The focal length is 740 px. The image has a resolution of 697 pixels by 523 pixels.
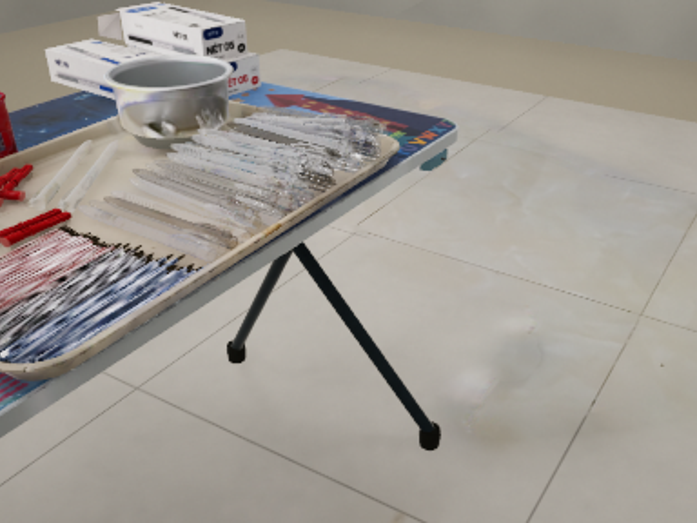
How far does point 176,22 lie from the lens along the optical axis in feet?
2.698

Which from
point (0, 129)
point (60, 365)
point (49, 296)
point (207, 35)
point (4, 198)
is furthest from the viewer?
point (207, 35)

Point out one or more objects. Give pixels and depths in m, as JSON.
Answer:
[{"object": "gray cup", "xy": [149, 113], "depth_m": 0.655}, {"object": "white pen box", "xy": [144, 19], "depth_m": 0.852}, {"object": "clear pen barrel", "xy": [233, 206], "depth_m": 0.539}]

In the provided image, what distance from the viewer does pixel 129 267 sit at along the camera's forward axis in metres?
0.487

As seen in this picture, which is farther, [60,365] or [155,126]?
[155,126]

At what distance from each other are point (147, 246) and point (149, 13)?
447mm

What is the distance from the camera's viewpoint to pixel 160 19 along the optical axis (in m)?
0.839

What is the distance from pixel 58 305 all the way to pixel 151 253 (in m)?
0.084

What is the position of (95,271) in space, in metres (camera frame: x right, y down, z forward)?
(-0.165, 0.006, 0.487)

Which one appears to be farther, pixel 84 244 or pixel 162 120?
pixel 162 120

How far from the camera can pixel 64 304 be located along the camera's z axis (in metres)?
0.449

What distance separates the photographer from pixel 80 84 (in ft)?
2.812

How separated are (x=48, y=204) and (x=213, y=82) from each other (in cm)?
17.6

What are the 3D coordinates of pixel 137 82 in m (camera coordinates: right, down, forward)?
(-0.204, -0.173, 0.722)

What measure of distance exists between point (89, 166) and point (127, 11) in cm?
30.5

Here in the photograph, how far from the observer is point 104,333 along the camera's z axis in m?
0.409

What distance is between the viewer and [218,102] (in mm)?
678

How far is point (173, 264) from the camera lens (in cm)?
49.3
